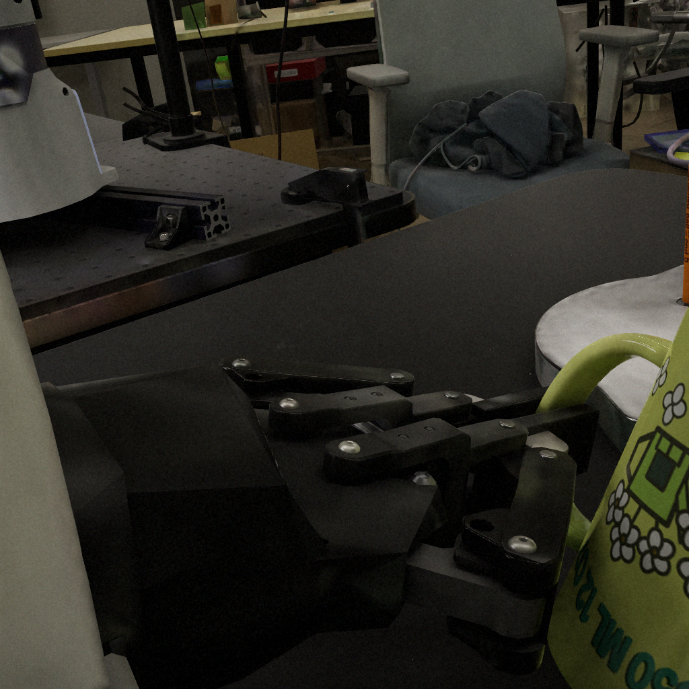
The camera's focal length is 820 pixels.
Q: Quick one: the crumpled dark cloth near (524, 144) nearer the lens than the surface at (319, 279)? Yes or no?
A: No.
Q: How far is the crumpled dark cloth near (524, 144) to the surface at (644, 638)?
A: Looks like 66.4 inches.
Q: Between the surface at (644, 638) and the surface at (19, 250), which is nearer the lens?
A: The surface at (644, 638) is closer to the camera.
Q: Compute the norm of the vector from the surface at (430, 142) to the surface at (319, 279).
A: Approximately 53.9 inches.
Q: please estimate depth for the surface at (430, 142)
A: Looks like 74.6 inches.
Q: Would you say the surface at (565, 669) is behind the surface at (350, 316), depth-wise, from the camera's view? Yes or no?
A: No.
